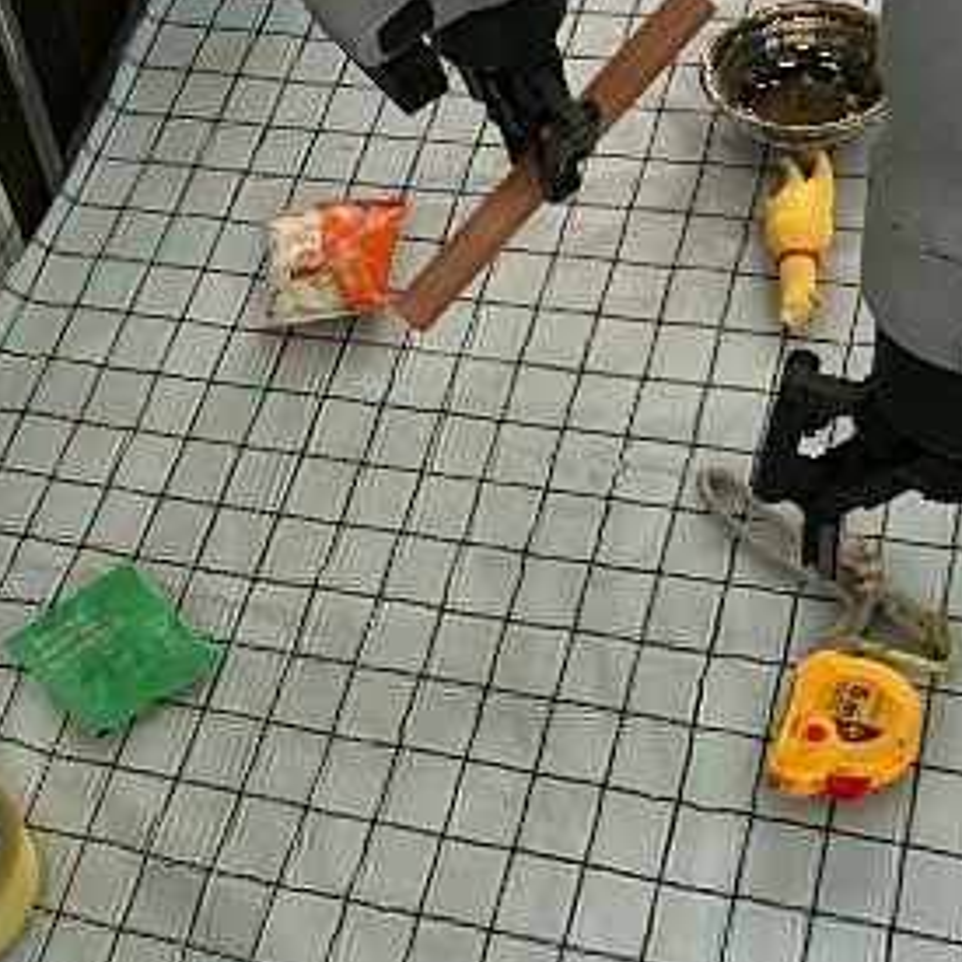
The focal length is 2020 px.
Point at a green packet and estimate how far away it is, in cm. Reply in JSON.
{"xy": [113, 676], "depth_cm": 115.7}
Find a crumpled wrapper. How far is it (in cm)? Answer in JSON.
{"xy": [306, 285], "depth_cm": 129.6}
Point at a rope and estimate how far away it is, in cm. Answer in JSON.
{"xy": [848, 564], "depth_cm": 110.3}
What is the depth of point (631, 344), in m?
1.25
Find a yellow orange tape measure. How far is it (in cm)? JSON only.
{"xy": [827, 750], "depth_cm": 101.1}
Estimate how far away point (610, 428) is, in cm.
121.0
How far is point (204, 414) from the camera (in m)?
1.28
